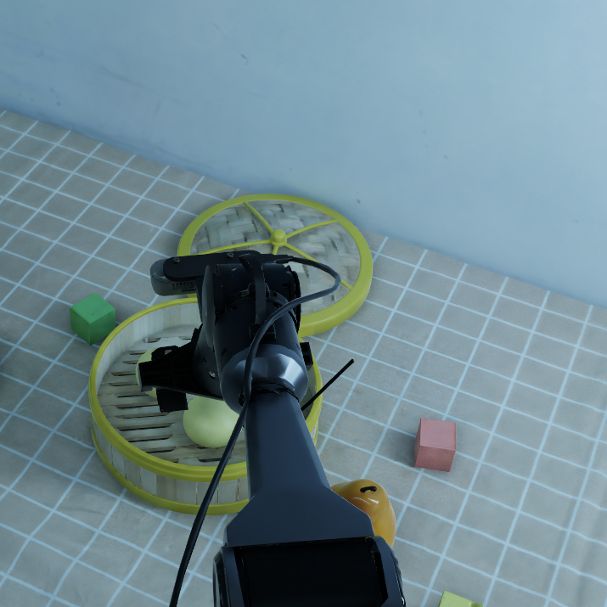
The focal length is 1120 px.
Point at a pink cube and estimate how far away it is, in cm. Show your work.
Location: (436, 440)
Edges: (432, 469), (439, 420)
Size in the image = √((439 - 432)² + (469 - 420)²) = 49 px
Actual size ≈ 4.7 cm
Distance = focal length × actual size / size in the image = 1120 × 4.7 / 49 = 107.4 cm
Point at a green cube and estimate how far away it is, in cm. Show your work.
Location: (100, 316)
Edges: (76, 333), (107, 302)
Size in the image = √((107 - 76)² + (333 - 302)²) = 44 px
Actual size ≈ 4.7 cm
Distance = focal length × actual size / size in the image = 1120 × 4.7 / 44 = 119.6 cm
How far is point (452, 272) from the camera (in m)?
1.263
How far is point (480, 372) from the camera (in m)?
1.159
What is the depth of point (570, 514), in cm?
103.7
